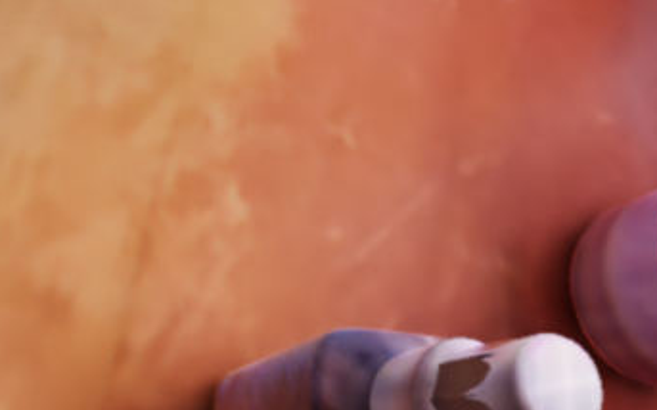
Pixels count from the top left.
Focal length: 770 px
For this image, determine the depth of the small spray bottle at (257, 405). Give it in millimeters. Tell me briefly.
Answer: The range from the camera to the small spray bottle at (257, 405) is 197 mm.
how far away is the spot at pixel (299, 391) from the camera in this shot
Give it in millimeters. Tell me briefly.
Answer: The spot at pixel (299, 391) is at a depth of 172 mm.
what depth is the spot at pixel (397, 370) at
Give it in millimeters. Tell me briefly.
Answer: The camera sees the spot at pixel (397, 370) at a depth of 155 mm.
